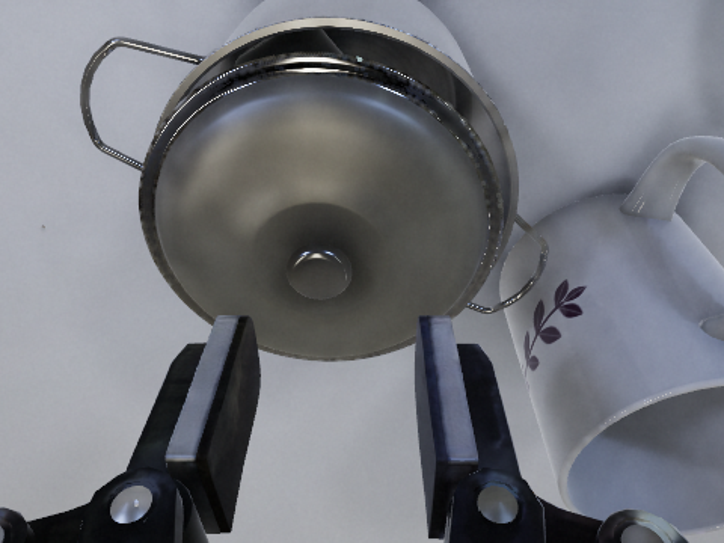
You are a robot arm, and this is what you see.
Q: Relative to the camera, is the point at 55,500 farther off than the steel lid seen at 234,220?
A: Yes.
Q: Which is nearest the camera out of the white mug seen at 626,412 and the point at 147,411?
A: white mug seen at 626,412
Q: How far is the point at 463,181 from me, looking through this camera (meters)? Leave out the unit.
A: 0.131
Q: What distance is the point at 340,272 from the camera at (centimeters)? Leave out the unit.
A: 13.2
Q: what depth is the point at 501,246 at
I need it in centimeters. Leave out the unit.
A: 14.9
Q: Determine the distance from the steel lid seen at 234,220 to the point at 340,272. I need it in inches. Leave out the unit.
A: 1.1
